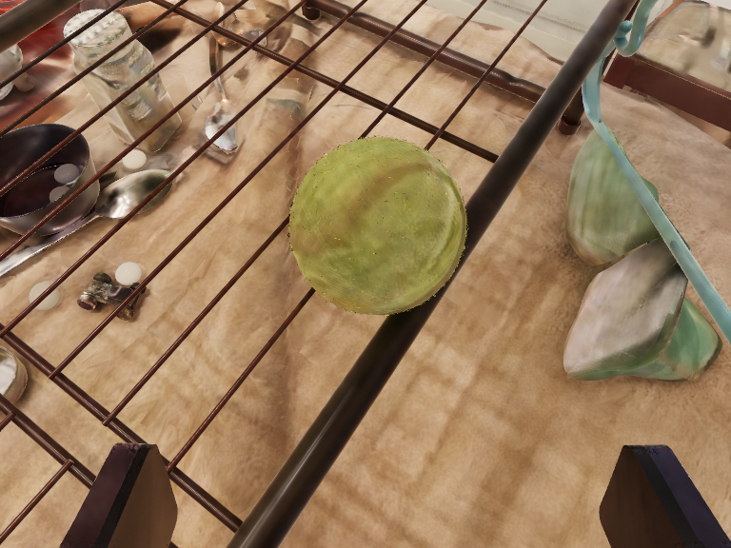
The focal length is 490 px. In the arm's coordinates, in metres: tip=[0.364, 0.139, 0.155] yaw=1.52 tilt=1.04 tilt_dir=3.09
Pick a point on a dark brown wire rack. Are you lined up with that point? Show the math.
Dark brown wire rack: at (324, 435)
Going straight down, the gripper lands at: (375, 497)
Gap right in the image ≈ -0.020 m
Gap up in the image ≈ 0.010 m
Image right, in the arm's axes = (cos(yaw), sin(yaw)) = (cos(1.52), sin(1.52)) = (0.051, 0.999)
Image up, in the arm's axes = (-sin(yaw), cos(yaw)) = (-0.999, 0.051)
Move = gap right × image right + gap up × image up = -0.020 × (0.051, 0.999) + 0.010 × (-0.999, 0.051) = (-0.011, -0.019) m
Target = tip + move = (0.364, 0.139) + (-0.011, -0.019) = (0.353, 0.120) m
Length of the move = √((-0.011)² + (-0.019)²) = 0.022 m
Lined up (within 0.02 m)? 0.022 ≥ 0.02, so no
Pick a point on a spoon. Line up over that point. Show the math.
Spoon: at (132, 194)
Going straight down, the gripper lands at: (375, 497)
Gap right in the image ≈ -0.188 m
Gap up in the image ≈ 0.217 m
Image right, in the arm's axes = (cos(yaw), sin(yaw)) = (cos(1.52), sin(1.52)) = (0.051, 0.999)
Image up, in the arm's axes = (-sin(yaw), cos(yaw)) = (-0.999, 0.051)
Move = gap right × image right + gap up × image up = -0.188 × (0.051, 0.999) + 0.217 × (-0.999, 0.051) = (-0.226, -0.177) m
Target = tip + move = (0.364, 0.139) + (-0.226, -0.177) = (0.138, -0.038) m
Length of the move = √((-0.226)² + (-0.177)²) = 0.287 m
Lined up before the move (within 0.02 m)? 0.287 ≥ 0.02, so no
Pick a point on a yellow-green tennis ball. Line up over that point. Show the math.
Yellow-green tennis ball: at (381, 216)
Going straight down, the gripper lands at: (375, 497)
Gap right in the image ≈ 0.000 m
Gap up in the image ≈ 0.064 m
Image right, in the arm's axes = (cos(yaw), sin(yaw)) = (cos(1.52), sin(1.52)) = (0.051, 0.999)
Image up, in the arm's axes = (-sin(yaw), cos(yaw)) = (-0.999, 0.051)
Move = gap right × image right + gap up × image up = 0.000 × (0.051, 0.999) + 0.064 × (-0.999, 0.051) = (-0.064, 0.003) m
Target = tip + move = (0.364, 0.139) + (-0.064, 0.003) = (0.300, 0.142) m
Length of the move = √((-0.064)² + 0.003²) = 0.064 m
Lined up before the move (within 0.02 m)? 0.064 ≥ 0.02, so no
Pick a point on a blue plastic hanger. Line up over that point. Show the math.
Blue plastic hanger: at (689, 264)
Going straight down, the gripper lands at: (375, 497)
Gap right in the image ≈ 0.137 m
Gap up in the image ≈ 0.084 m
Image right, in the arm's axes = (cos(yaw), sin(yaw)) = (cos(1.52), sin(1.52)) = (0.051, 0.999)
Image up, in the arm's axes = (-sin(yaw), cos(yaw)) = (-0.999, 0.051)
Move = gap right × image right + gap up × image up = 0.137 × (0.051, 0.999) + 0.084 × (-0.999, 0.051) = (-0.077, 0.141) m
Target = tip + move = (0.364, 0.139) + (-0.077, 0.141) = (0.287, 0.280) m
Length of the move = √((-0.077)² + 0.141²) = 0.161 m
Lined up before the move (within 0.02 m)? 0.161 ≥ 0.02, so no
